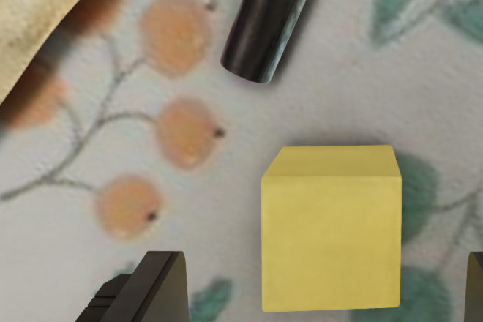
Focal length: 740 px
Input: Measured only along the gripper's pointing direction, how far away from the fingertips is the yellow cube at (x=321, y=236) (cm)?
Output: ~2.7 centimetres
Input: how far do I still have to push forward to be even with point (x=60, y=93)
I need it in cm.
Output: ~6.3 centimetres
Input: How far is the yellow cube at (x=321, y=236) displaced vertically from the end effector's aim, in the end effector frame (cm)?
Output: 0.4 centimetres up
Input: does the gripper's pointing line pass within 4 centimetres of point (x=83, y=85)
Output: No
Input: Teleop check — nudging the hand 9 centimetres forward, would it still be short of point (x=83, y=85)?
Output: No
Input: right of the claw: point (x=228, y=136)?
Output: No
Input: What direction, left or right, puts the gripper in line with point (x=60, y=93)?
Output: Left
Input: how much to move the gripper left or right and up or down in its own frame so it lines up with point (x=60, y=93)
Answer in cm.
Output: 7.3 centimetres left and 3.3 centimetres up
